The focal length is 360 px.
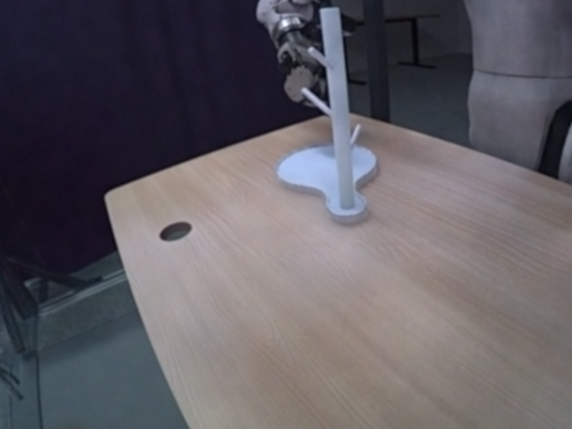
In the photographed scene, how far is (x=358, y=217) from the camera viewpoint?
0.46 meters

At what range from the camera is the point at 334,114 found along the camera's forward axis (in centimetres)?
40.7

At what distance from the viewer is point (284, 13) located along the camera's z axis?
64.5 cm

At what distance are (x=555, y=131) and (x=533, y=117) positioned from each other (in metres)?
0.07

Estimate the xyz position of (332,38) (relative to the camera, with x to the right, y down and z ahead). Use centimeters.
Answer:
(4.9, -19.0, 35.8)

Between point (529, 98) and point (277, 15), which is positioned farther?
point (277, 15)

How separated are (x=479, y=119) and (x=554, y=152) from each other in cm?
16.2

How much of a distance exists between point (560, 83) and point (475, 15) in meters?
0.20

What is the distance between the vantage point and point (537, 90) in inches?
18.94

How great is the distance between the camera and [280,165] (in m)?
0.62

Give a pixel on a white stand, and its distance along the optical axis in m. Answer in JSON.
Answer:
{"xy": [331, 164], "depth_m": 0.598}

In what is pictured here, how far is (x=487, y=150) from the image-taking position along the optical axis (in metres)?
0.61

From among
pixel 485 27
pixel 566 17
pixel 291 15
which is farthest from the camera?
pixel 291 15

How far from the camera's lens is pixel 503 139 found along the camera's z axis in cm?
56.3

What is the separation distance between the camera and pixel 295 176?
578 millimetres

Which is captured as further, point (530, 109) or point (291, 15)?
point (291, 15)

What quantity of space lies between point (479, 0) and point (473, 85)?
0.17 metres

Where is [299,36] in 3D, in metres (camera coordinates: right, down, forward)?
(0.023, -0.325, 0.609)
